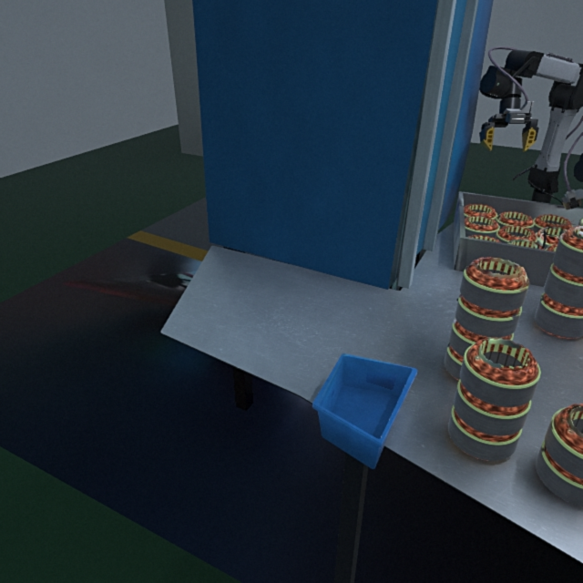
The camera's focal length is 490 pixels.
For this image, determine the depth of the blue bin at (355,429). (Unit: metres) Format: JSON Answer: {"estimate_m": 0.76}
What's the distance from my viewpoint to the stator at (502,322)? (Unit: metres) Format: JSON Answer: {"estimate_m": 0.87}
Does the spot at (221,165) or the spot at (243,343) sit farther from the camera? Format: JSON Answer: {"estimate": "spot at (221,165)"}
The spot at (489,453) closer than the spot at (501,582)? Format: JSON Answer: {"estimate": true}
